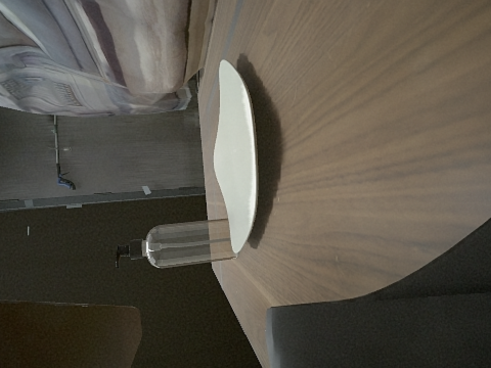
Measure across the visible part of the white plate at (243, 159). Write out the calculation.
Real size ≈ 22.9 cm
Edge pixels: (235, 68), (235, 253)
Size in pixels = 253 - 68 = 185 px
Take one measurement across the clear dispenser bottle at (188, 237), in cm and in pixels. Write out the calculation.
Real size ≈ 6.6 cm
Edge pixels: (186, 222), (192, 264)
Size in pixels = sqrt((192 - 186)^2 + (264 - 222)^2) = 42 px
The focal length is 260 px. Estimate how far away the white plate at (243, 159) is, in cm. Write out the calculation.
Depth = focal length * real size / size in pixels = 260 * 22.9 / 185 = 32.2 cm
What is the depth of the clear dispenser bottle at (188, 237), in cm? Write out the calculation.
Depth = focal length * real size / size in pixels = 260 * 6.6 / 42 = 40.9 cm
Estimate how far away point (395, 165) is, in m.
0.114
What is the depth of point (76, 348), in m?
0.053
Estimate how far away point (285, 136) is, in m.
0.222
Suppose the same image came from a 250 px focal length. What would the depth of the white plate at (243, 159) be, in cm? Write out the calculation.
Depth = focal length * real size / size in pixels = 250 * 22.9 / 185 = 30.9 cm
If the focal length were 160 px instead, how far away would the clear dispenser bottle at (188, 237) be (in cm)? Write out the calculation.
Depth = focal length * real size / size in pixels = 160 * 6.6 / 42 = 25.1 cm
